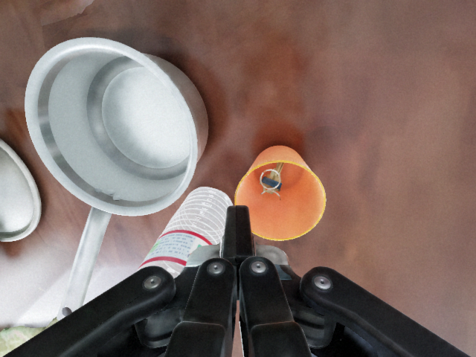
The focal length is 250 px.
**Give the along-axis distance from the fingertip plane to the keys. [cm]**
about 14.7 centimetres

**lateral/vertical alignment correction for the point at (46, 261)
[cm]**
31.1 centimetres to the left and 22.3 centimetres down

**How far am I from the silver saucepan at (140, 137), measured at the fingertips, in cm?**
about 21.5 centimetres

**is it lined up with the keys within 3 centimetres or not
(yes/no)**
no

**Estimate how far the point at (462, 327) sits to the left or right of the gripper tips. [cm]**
31.2 centimetres to the right

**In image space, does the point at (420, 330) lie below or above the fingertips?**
below

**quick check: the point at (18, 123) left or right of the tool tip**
left

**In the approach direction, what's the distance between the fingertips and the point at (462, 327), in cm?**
about 12.5 centimetres

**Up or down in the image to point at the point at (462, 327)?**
down

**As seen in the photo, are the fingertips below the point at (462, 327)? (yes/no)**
no

